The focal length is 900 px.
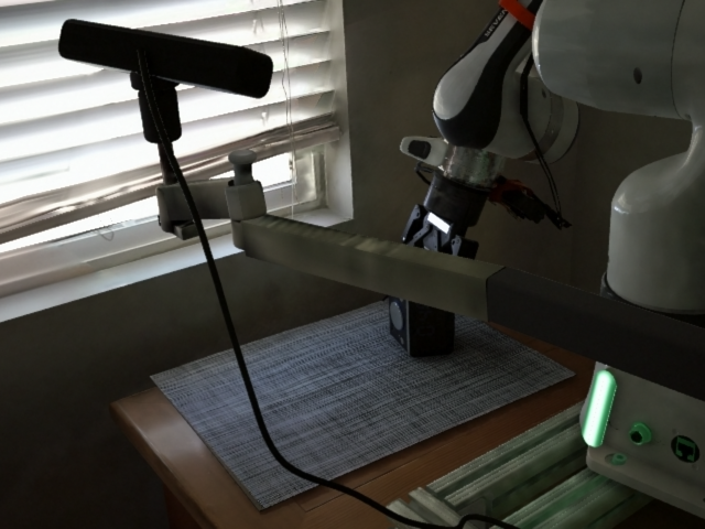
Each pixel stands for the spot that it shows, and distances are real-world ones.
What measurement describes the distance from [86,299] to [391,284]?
2.546ft

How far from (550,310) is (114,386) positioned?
3.052ft

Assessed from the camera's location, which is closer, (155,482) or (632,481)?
(632,481)

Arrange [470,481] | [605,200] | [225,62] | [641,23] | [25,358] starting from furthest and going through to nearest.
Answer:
1. [605,200]
2. [25,358]
3. [470,481]
4. [641,23]
5. [225,62]

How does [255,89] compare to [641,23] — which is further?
[641,23]

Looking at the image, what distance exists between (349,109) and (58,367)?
0.538m

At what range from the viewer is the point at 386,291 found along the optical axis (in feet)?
1.647

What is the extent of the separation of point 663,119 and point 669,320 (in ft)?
3.721

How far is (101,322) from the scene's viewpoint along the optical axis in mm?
1203

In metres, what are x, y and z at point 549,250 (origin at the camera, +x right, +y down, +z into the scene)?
(0.363, -0.025, 1.664)

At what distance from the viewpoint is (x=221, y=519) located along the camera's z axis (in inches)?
36.70

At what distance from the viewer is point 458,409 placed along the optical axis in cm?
108.9

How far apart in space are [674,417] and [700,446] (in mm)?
29

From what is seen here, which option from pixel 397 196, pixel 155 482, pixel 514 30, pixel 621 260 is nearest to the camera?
pixel 621 260

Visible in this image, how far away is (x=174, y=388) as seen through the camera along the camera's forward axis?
1.168 metres

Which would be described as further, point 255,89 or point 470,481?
point 470,481

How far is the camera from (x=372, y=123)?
4.424 ft

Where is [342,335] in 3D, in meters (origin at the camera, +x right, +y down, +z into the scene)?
(-0.015, 0.100, 1.274)

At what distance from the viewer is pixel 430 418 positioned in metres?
1.076

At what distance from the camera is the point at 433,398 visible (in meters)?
1.115

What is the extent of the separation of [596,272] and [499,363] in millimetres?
553

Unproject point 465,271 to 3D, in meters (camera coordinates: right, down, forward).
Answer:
(0.058, 0.004, 0.460)

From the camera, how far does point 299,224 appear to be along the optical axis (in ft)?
1.816
